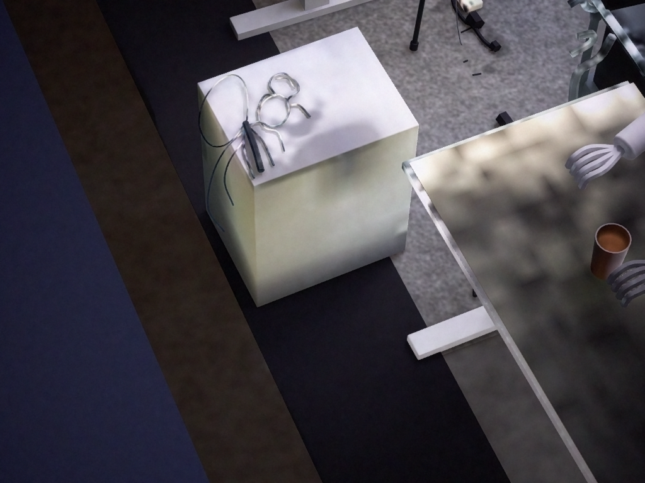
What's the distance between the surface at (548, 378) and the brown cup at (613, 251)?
0.34 metres
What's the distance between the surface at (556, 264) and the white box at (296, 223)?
0.81 metres
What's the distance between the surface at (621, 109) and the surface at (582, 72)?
0.22 metres
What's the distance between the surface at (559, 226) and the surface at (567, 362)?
0.35 metres
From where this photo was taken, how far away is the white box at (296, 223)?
4.24 metres
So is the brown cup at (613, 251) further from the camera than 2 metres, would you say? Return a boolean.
True
